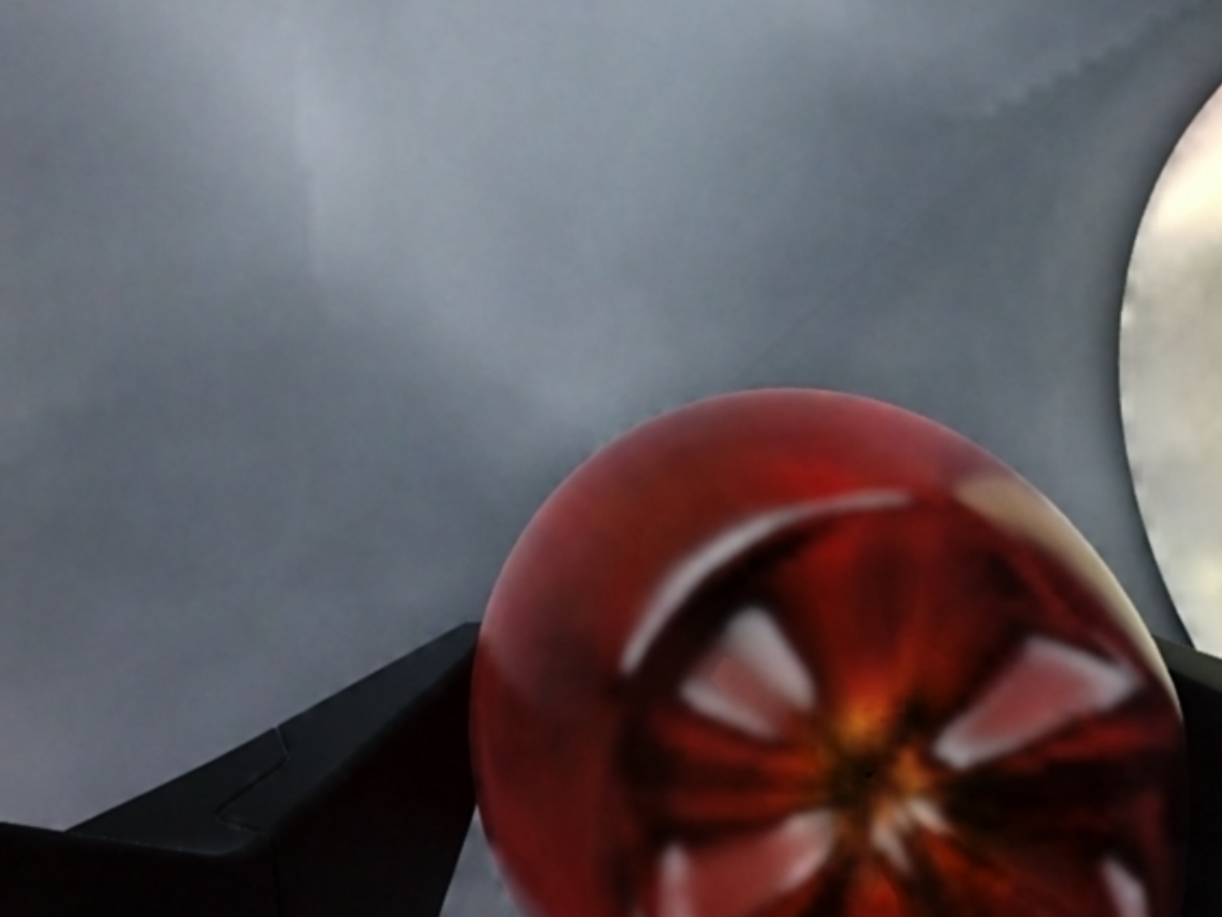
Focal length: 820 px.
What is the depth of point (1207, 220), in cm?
14.4
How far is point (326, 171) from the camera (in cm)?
16.0
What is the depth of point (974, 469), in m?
0.07
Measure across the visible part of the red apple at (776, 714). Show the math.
Real span ≈ 5.7 cm
Edge pixels: (469, 714), (1182, 714)
Span in pixels = 1182 - 469 = 713 px
